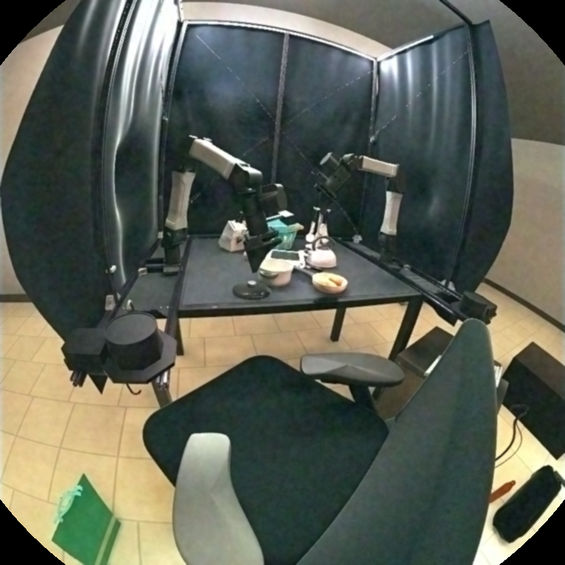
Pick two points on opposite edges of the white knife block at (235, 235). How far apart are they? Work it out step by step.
Real size ≈ 13.1 cm
Opposite edges: (228, 250), (241, 223)
Size in the image = √((241 − 228)² + (250 − 223)²) = 30 px
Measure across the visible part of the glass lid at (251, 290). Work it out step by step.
Real size ≈ 11.2 cm
Opposite edges: (232, 290), (270, 290)
Size in the image = 270 − 232 = 38 px
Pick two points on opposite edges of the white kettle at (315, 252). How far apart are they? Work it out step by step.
Real size ≈ 11.8 cm
Opposite edges: (304, 252), (333, 252)
Size in the image = 333 − 304 = 29 px
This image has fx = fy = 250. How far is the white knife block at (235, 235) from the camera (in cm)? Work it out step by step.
Depth = focal length × real size / size in the image = 250 × 13.1 / 30 = 109.2 cm
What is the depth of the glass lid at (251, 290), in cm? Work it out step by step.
Depth = focal length × real size / size in the image = 250 × 11.2 / 38 = 73.7 cm
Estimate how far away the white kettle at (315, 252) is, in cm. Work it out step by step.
Depth = focal length × real size / size in the image = 250 × 11.8 / 29 = 101.7 cm
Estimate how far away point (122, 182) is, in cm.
75.3
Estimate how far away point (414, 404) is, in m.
0.437
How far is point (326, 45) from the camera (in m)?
0.963
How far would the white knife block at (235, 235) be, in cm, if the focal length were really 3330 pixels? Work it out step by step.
Depth = focal length × real size / size in the image = 3330 × 13.1 / 30 = 1454.1 cm
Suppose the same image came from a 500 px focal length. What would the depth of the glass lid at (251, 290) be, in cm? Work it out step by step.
Depth = focal length × real size / size in the image = 500 × 11.2 / 38 = 147.4 cm
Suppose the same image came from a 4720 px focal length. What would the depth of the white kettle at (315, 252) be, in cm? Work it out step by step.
Depth = focal length × real size / size in the image = 4720 × 11.8 / 29 = 1920.6 cm
